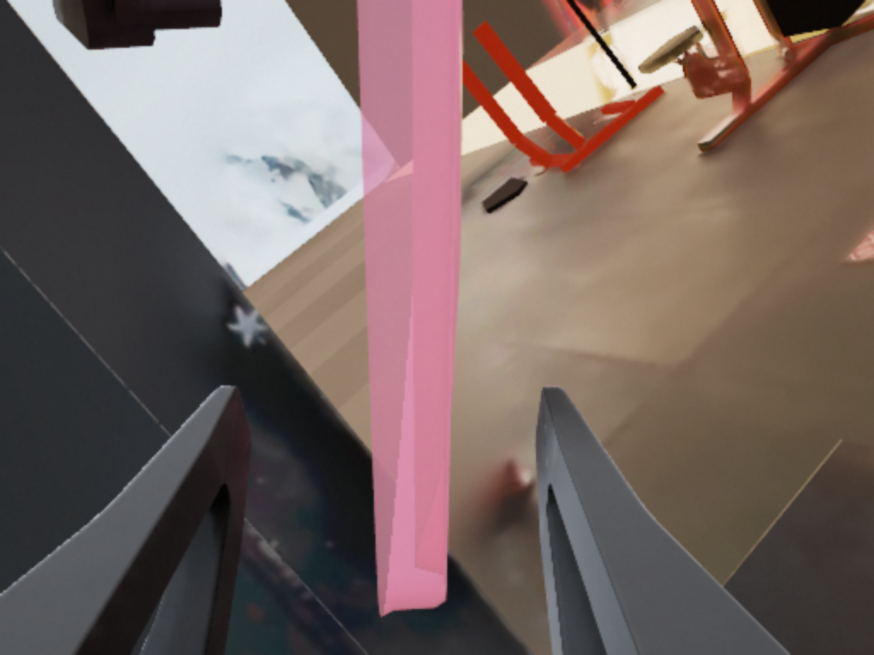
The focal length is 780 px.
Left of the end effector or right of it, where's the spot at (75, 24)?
left
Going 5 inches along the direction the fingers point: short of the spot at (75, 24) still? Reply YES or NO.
NO
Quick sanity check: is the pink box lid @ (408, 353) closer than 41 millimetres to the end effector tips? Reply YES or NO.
YES
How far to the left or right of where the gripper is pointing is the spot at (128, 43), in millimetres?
left 57 millimetres
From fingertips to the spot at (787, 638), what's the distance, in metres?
0.448 metres
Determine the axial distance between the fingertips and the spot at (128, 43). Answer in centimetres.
7.8 centimetres
